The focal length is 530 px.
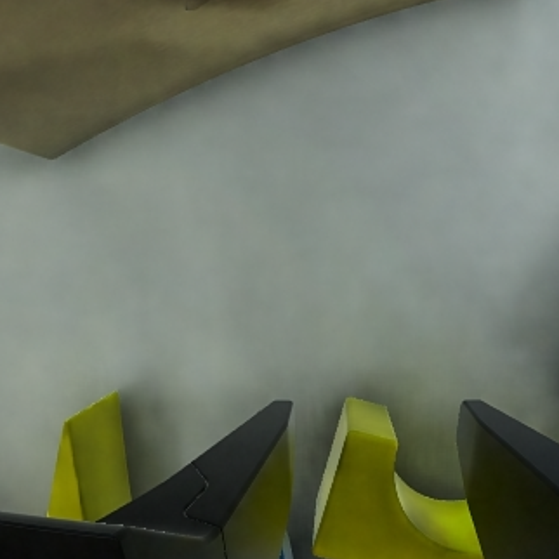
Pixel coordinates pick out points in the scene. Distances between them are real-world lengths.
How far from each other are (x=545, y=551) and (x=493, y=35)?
0.397 ft

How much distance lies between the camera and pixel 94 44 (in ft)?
0.300

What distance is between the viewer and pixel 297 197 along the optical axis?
12.9 centimetres

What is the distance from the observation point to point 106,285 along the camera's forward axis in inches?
5.33

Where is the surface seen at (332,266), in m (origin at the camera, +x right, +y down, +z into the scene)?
(0.013, -0.003, 0.128)

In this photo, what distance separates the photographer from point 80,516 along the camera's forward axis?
0.108 meters

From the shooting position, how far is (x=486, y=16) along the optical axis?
122mm

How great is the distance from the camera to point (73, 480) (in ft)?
0.353

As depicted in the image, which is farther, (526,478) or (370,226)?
(370,226)

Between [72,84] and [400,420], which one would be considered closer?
[72,84]

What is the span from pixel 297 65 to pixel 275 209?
0.124 ft

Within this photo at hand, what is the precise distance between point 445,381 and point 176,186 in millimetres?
83

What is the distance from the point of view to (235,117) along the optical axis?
5.14 inches

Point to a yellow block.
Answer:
(377, 532)

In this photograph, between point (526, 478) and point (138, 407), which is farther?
point (138, 407)

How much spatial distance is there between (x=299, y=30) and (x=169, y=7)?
0.040 metres

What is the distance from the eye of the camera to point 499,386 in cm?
12.4

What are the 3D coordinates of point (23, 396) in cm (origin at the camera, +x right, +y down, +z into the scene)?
(-7.5, 3.1, 14.0)
